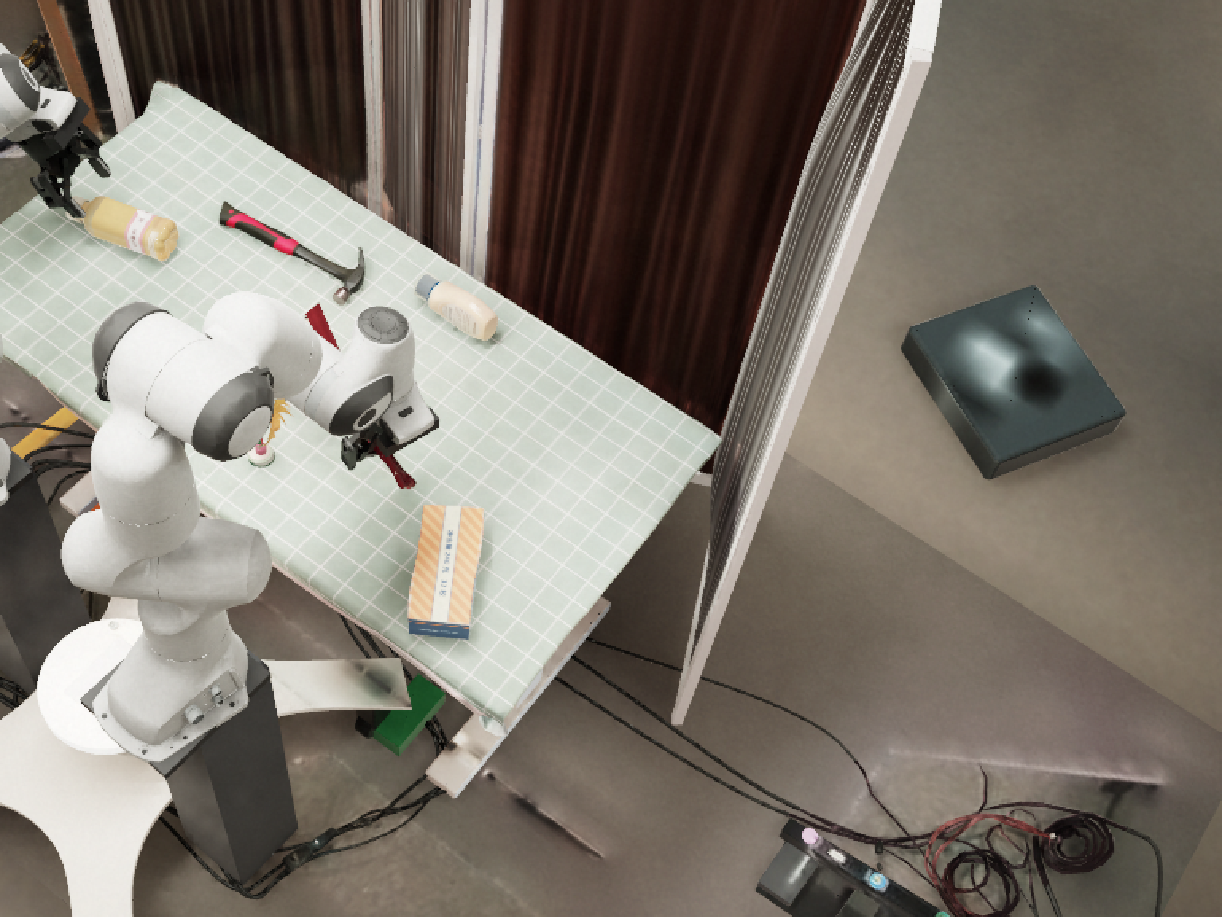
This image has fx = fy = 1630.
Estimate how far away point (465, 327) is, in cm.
266.5
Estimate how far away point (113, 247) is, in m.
2.710
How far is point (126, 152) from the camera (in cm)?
281.7
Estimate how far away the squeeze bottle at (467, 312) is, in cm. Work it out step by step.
Physical size: about 12.7 cm
Edge pixels: (431, 288), (495, 331)
Apparent size = sqrt((495 - 431)^2 + (331 - 288)^2) = 77 px
Depth = focal length * physical size / apparent size = 1630 * 12.7 / 77 = 268.8 cm
